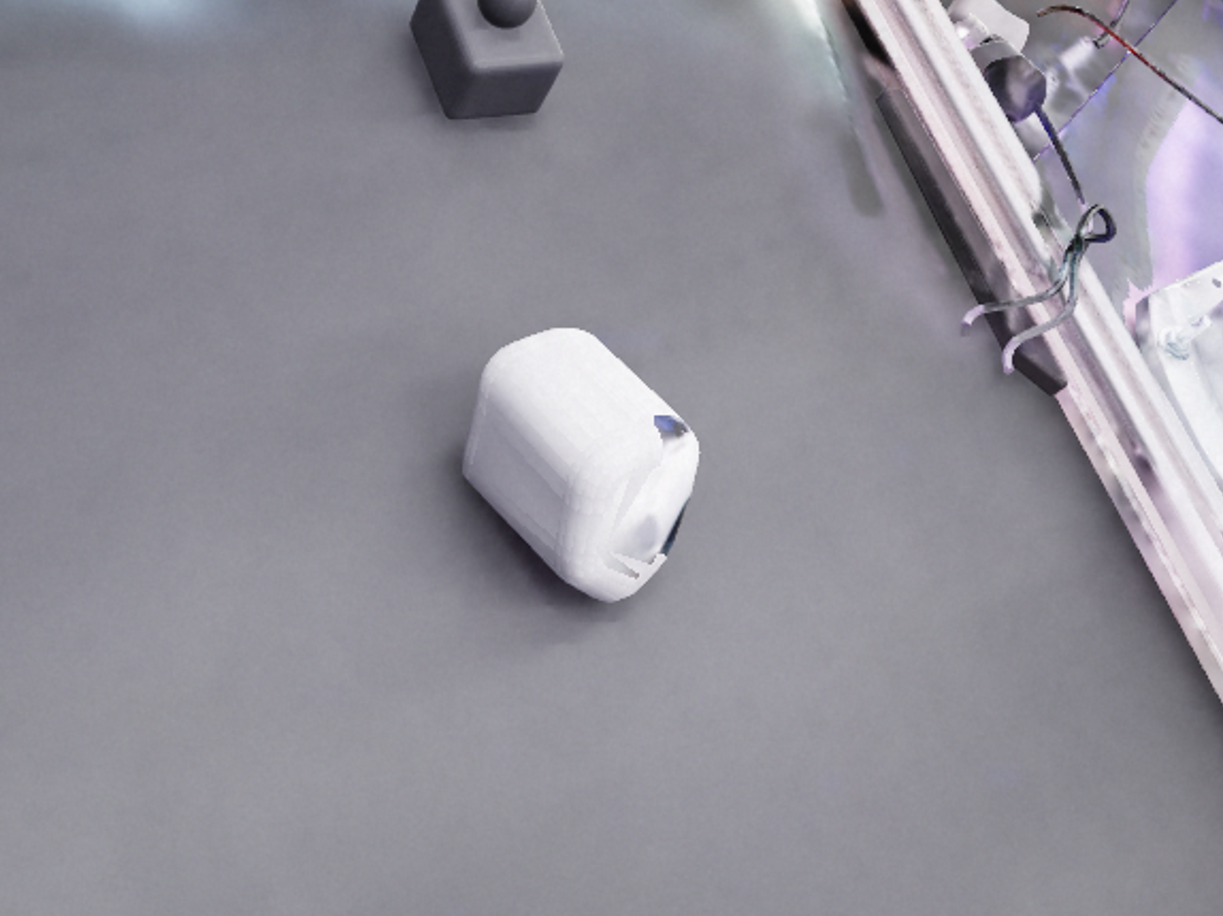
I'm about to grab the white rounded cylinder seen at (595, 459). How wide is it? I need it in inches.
3.9 inches
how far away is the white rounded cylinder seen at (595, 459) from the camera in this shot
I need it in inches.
22.1 inches
